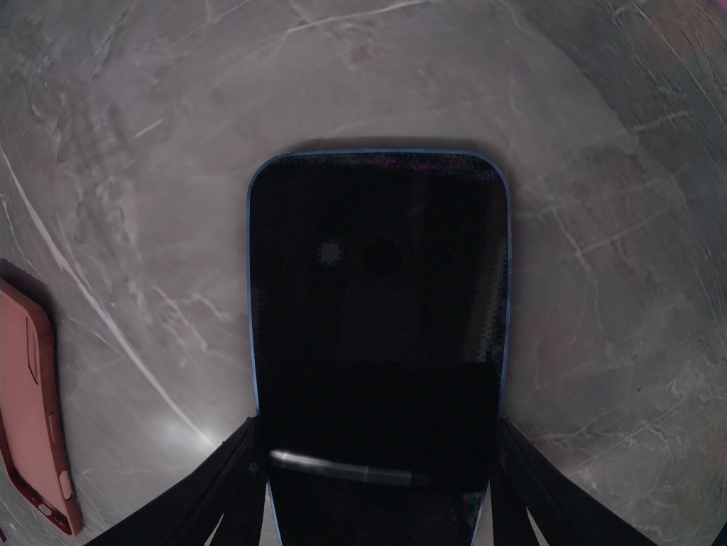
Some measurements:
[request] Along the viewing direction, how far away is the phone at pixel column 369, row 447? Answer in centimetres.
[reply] Approx. 8.9cm.
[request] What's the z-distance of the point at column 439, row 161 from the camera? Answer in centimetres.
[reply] Approx. 8.3cm.
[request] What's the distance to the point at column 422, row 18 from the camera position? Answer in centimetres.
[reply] Approx. 9.0cm.
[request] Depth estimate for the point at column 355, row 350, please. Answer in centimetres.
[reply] Approx. 8.7cm.
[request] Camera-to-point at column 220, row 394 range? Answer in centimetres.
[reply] Approx. 9.8cm.
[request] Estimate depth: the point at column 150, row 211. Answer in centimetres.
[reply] Approx. 9.7cm.
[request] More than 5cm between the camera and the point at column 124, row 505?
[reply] Yes.
